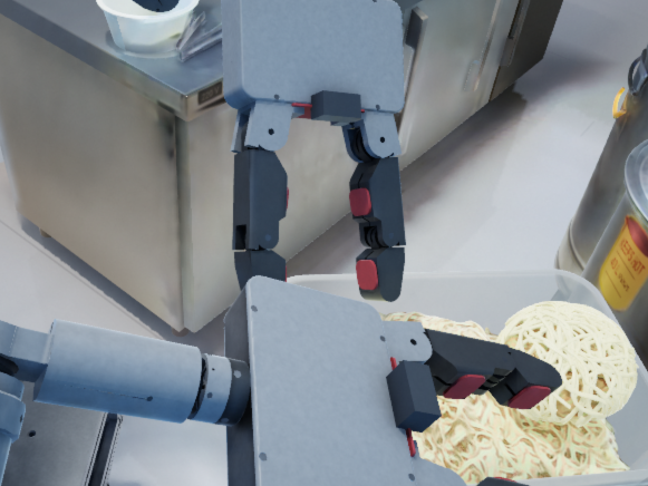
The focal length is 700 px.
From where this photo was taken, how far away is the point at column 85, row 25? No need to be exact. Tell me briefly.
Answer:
Depth: 1.4 metres.
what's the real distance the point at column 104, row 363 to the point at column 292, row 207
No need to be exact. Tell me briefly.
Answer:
About 1.4 metres, straight-line.
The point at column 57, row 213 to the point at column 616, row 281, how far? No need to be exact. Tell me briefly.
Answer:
1.4 metres
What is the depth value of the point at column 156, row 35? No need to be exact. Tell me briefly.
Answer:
1.3 metres or so.
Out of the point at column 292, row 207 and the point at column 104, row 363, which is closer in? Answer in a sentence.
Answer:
The point at column 104, row 363 is closest.
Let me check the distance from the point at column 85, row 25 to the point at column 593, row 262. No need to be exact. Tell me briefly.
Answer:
Around 1.0 metres, point to point.
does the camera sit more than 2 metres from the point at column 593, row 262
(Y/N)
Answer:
N.
